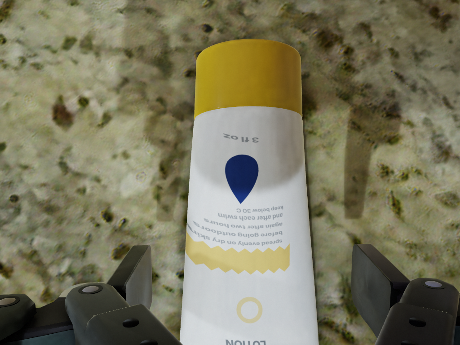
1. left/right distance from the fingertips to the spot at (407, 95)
7.1 centimetres right
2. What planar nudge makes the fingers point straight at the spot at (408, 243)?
6.6 centimetres right, 0.4 centimetres up
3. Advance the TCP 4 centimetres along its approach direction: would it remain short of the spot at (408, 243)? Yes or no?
no
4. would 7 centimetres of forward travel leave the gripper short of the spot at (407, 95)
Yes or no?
no
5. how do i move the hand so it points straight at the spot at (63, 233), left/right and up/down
7.8 centimetres left, 0.8 centimetres up
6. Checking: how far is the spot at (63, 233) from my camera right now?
17.3 centimetres
